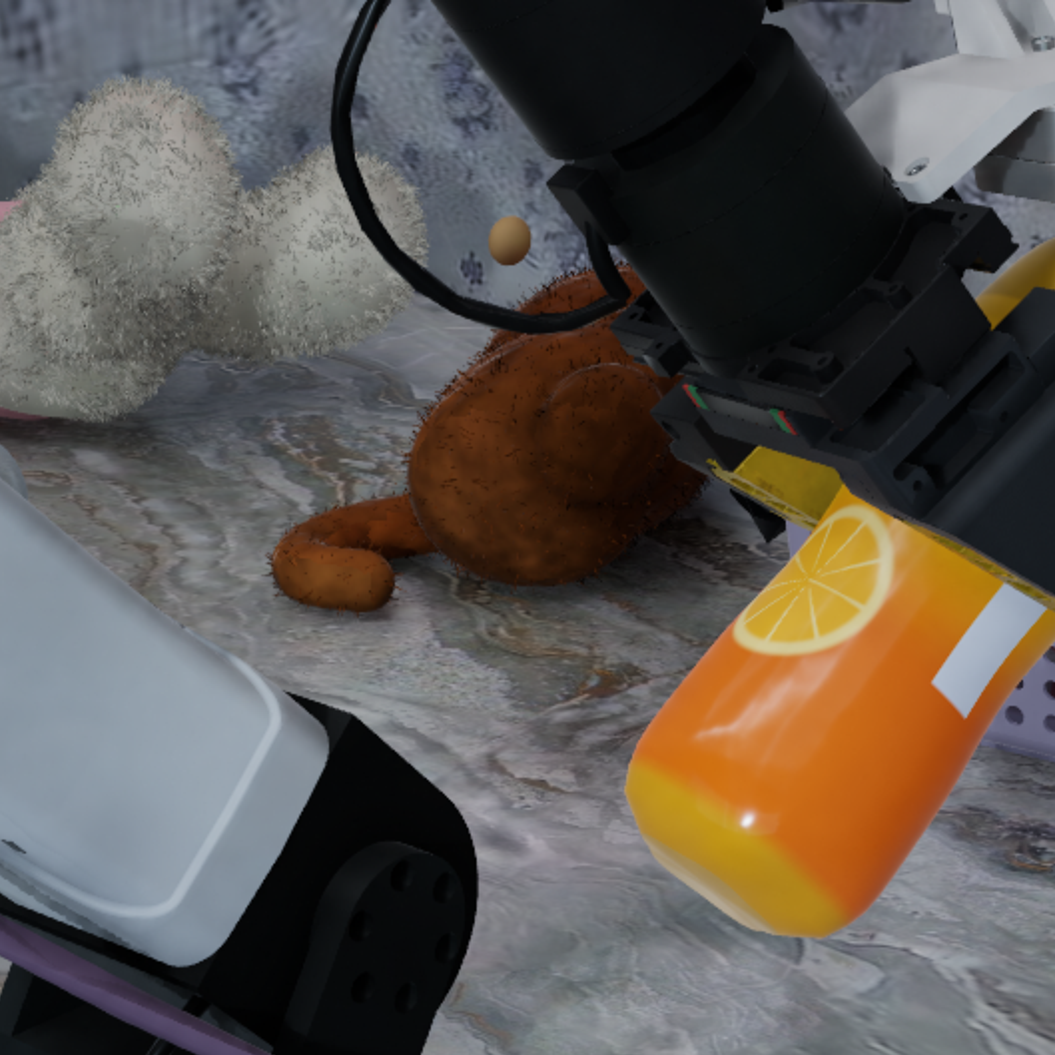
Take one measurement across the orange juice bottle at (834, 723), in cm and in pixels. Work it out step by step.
Actual size ≈ 6.3 cm
Endpoints: (716, 641), (945, 800)
Size in the image = √((945 - 716)² + (800 - 641)²) = 279 px
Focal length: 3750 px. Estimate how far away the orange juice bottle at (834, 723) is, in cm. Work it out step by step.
Distance = focal length · actual size / size in the image = 3750 · 6.3 / 279 = 84.7 cm
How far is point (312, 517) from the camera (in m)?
1.297
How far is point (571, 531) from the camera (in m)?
1.267
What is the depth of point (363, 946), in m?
0.736
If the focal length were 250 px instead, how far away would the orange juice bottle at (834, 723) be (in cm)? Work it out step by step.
Distance = focal length · actual size / size in the image = 250 · 6.3 / 279 = 5.6 cm
